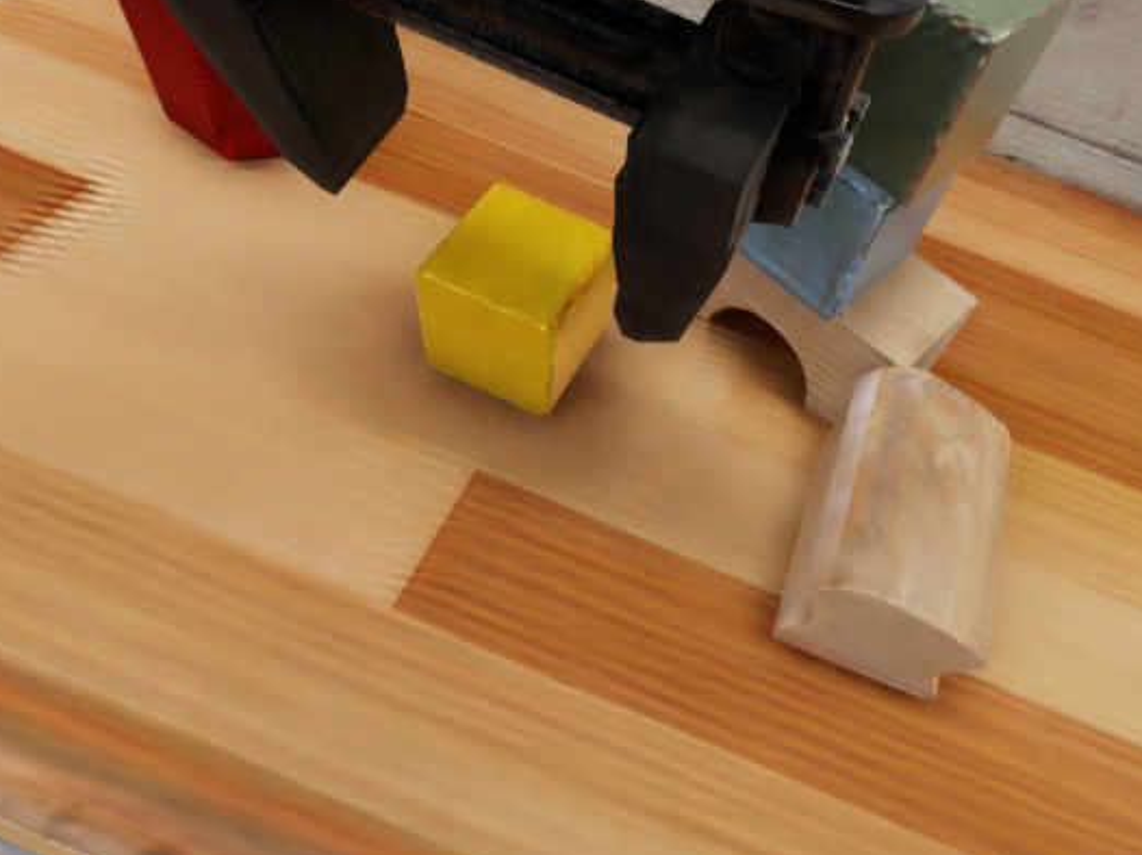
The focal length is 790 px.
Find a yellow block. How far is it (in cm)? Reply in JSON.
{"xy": [515, 330], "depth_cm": 14.4}
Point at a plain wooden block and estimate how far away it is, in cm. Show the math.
Position in the image: (915, 448)
Opposite edges: (871, 676), (952, 386)
Size in pixels = √((952 - 871)² + (676 - 386)²) = 301 px
Actual size ≈ 5.6 cm
Depth = focal length × actual size / size in pixels = 790 × 5.6 / 301 = 14.7 cm
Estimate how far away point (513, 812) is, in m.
0.12
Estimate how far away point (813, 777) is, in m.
0.14
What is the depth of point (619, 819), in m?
0.13
